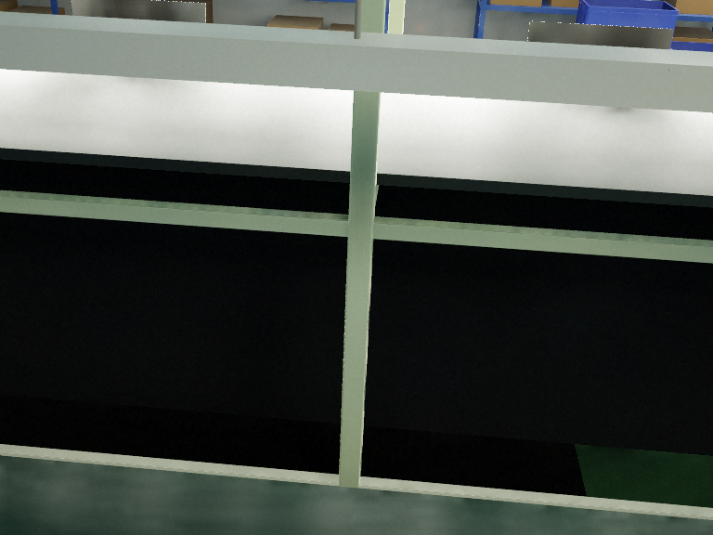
the depth at the spot at pixel column 517, row 383? Measure in feet. A rough figure will do.
roughly 5 ft
what depth is the spot at pixel column 128, row 476 at
Measure in feet. A rough figure will do.
roughly 5 ft
Where along the depth axis is the spot at pixel column 223, row 35, counting from the camera? Measure in feet. A rough figure will do.
roughly 3 ft
Give the depth of the spot at pixel column 6, row 400 relative to the camera. Measure in feet. A rough figure will do.
roughly 6 ft
How far from the spot at pixel column 223, row 35 is the spot at pixel column 217, row 429? Measure in feet. A rough figure will do.
roughly 3 ft
Estimate how far from the lens the spot at pixel column 217, row 429 is. Measure in feet. A rough figure will do.
roughly 6 ft
